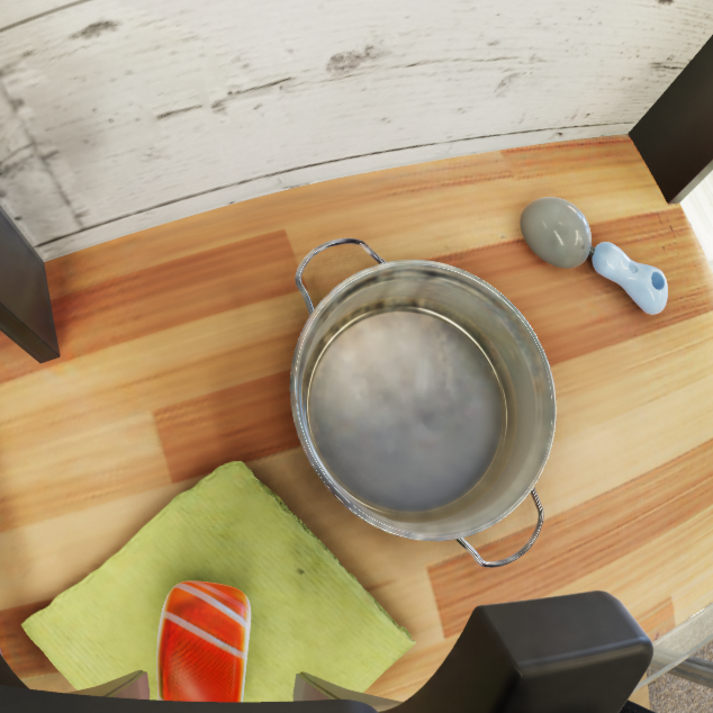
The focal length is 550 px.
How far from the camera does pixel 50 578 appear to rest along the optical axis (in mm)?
168

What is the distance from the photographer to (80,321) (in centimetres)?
19.8

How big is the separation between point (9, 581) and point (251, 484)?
0.341ft

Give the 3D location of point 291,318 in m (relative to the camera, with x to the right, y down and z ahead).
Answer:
(-0.025, -0.015, 0.213)

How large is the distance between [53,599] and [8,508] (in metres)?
0.041

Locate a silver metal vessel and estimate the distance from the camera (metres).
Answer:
[371, 396], 0.209 metres

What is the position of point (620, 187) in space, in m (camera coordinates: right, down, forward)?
(0.147, -0.093, 0.269)

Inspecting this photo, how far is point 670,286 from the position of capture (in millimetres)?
257

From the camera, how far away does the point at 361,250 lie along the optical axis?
0.227m

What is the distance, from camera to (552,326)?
0.235 m

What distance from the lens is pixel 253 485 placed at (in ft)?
0.602

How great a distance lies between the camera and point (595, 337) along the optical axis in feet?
0.780

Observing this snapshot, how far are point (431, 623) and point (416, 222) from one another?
0.540 feet

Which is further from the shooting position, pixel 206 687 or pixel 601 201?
pixel 601 201

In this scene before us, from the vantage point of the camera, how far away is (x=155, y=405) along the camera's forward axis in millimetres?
194

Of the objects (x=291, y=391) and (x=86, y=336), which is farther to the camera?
(x=86, y=336)

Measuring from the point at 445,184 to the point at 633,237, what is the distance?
106 millimetres

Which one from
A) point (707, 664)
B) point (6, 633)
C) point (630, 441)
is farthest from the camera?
point (707, 664)
